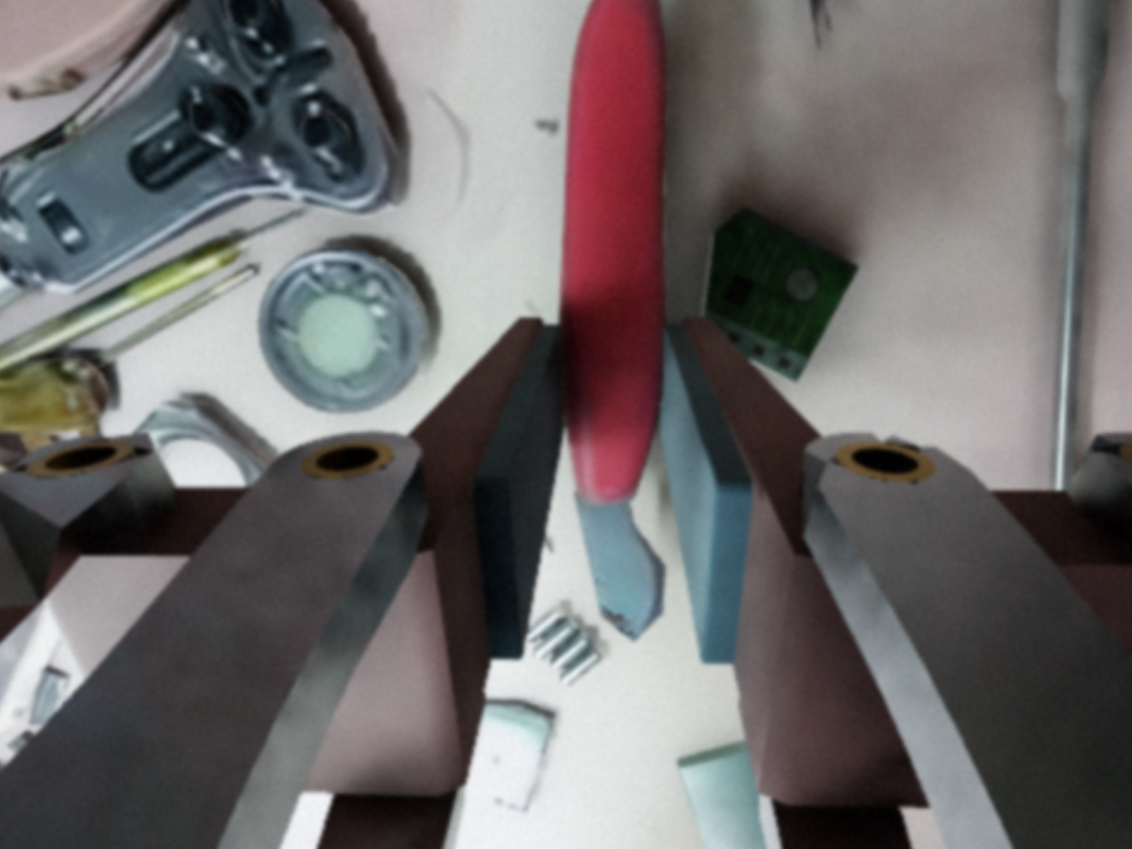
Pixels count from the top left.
Relative to the camera, the small green block sits at a depth of 12.3 cm.
The camera sees the grey watch case @ <330, 361> at a depth of 12.7 cm.
The width of the grey watch case @ <330, 361> is 3.4 cm.
